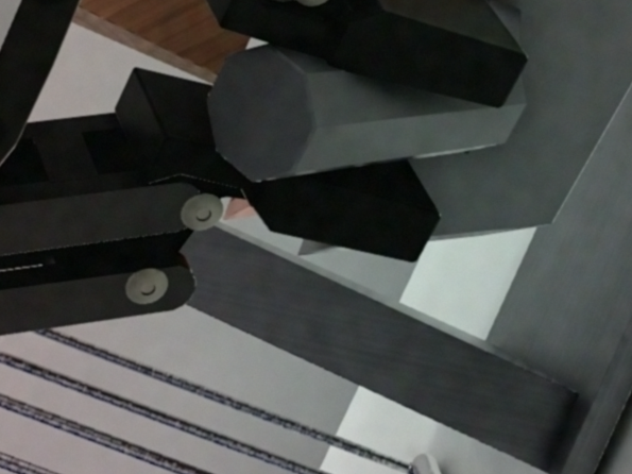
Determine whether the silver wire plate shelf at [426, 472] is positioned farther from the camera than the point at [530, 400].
yes
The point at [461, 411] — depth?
Roughly 0.358 m.
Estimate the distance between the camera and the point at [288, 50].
Its depth is about 0.215 m.
